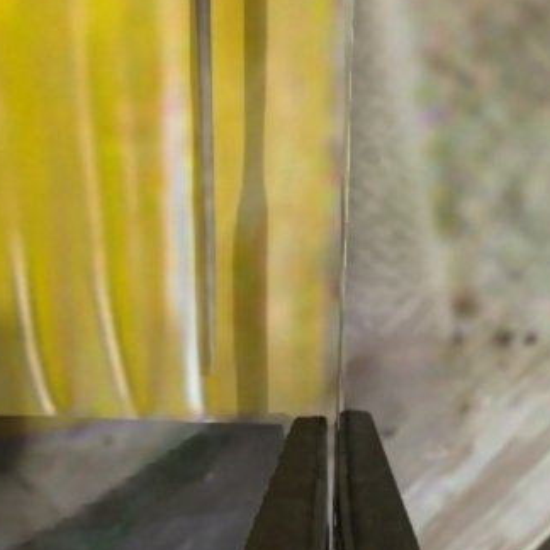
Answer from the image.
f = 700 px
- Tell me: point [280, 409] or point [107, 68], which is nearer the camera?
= point [107, 68]
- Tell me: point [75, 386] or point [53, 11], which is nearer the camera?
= point [53, 11]
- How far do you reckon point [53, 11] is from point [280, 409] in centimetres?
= 7.4
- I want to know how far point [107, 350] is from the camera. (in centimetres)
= 12.3
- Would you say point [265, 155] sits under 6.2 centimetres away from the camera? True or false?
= False.
